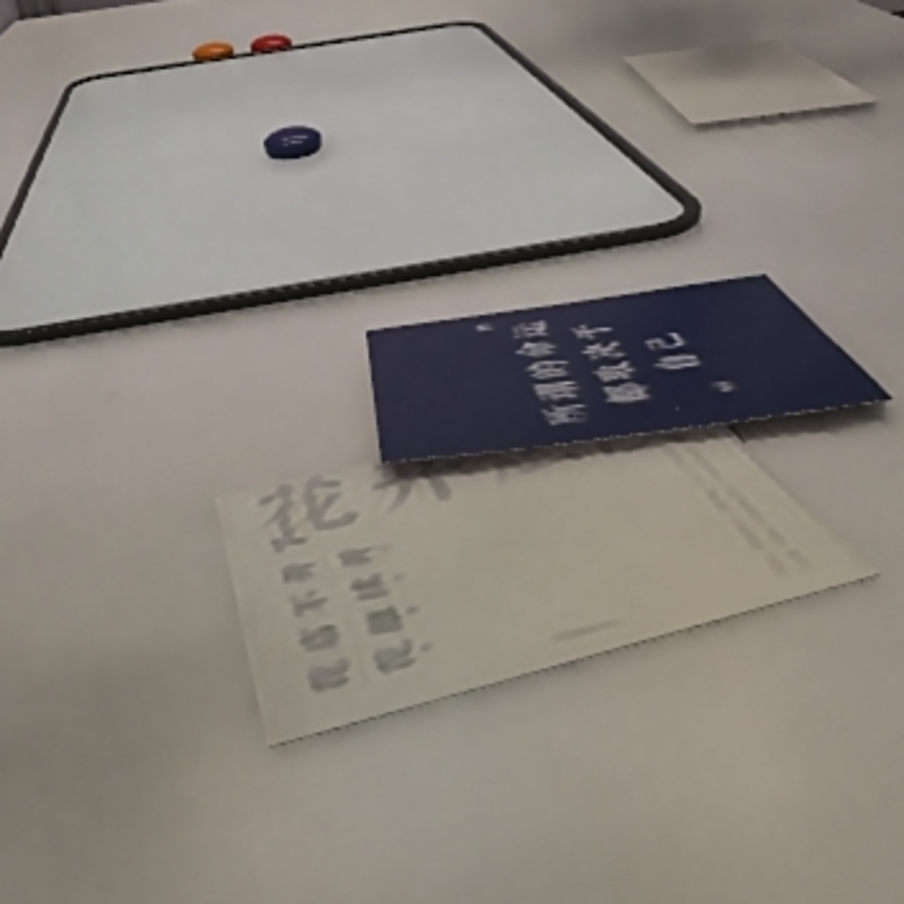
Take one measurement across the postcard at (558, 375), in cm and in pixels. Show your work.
True span ≈ 14.2 cm
Edge pixels: (374, 402), (829, 337)
Apparent span = √((829 - 374)² + (402 - 337)²) = 460 px
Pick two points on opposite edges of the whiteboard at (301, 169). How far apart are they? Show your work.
True span ≈ 29.8 cm
Edge pixels: (5, 219), (601, 120)
Apparent span = √((601 - 5)² + (219 - 120)²) = 604 px
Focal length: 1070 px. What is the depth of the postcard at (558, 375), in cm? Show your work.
Distance = focal length · true span / apparent span = 1070 · 14.2 / 460 = 33.0 cm
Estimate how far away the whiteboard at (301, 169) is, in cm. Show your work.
Distance = focal length · true span / apparent span = 1070 · 29.8 / 604 = 52.8 cm
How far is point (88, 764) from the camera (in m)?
0.221
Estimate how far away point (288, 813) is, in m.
0.205
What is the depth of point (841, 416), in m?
0.299
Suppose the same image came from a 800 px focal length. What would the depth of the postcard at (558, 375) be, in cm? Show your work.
Distance = focal length · true span / apparent span = 800 · 14.2 / 460 = 24.7 cm
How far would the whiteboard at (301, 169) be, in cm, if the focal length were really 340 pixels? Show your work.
Distance = focal length · true span / apparent span = 340 · 29.8 / 604 = 16.8 cm
